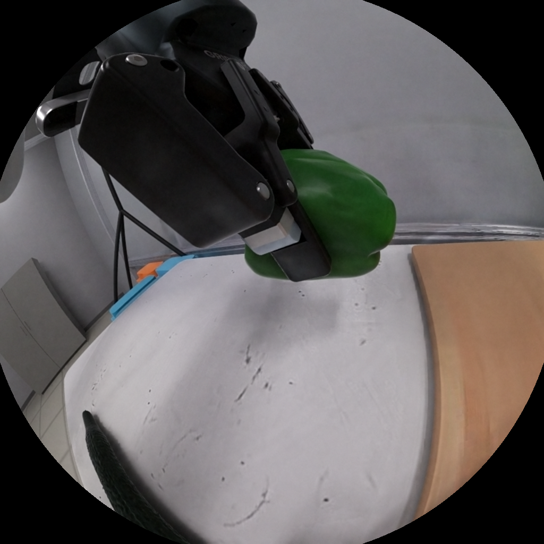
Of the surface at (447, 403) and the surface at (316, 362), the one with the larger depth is the surface at (316, 362).
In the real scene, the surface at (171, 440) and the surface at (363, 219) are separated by 261 millimetres, point to point.
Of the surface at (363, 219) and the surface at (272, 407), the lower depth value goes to the surface at (363, 219).
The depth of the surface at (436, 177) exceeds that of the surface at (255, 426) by 190 millimetres.
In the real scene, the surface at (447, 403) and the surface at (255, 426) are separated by 165 millimetres, point to point.
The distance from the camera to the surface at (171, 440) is 140 millimetres.
